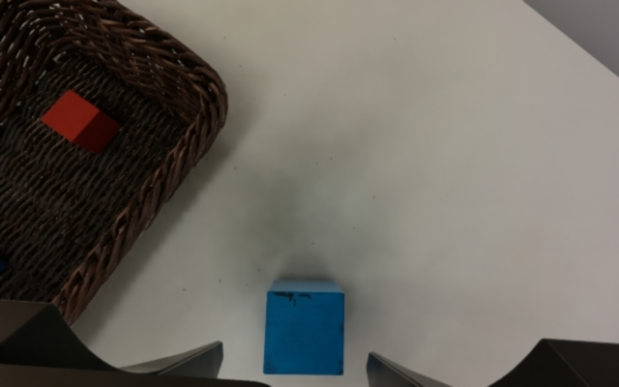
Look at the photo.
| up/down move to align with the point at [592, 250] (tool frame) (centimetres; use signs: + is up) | -1.0 |
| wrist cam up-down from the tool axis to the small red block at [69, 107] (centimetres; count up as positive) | 10.7 |
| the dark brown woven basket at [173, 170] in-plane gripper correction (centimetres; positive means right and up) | [-7.6, 7.6] |
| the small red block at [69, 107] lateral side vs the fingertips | left |
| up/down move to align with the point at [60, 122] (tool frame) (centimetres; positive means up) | 9.8 |
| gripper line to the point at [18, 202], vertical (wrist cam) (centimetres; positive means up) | 3.9 |
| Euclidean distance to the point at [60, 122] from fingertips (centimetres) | 21.8 |
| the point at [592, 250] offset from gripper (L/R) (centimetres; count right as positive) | 24.7 |
